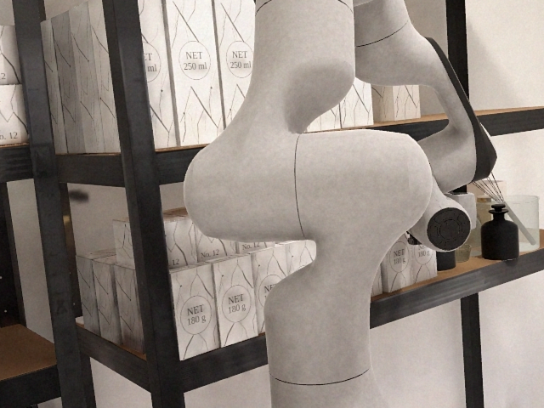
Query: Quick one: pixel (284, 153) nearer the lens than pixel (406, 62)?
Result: yes
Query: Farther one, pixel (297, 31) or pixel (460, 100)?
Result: pixel (460, 100)
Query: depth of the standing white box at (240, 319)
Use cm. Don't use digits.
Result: one hundred twenty centimetres
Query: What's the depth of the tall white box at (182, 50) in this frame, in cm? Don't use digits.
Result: one hundred sixteen centimetres
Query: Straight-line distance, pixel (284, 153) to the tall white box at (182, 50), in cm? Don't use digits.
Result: fifty-two centimetres
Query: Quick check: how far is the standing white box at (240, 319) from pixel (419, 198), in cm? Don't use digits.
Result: fifty-nine centimetres
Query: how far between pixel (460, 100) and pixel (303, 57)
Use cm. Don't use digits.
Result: forty-three centimetres
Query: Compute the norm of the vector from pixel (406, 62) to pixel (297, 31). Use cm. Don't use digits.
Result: thirty-two centimetres
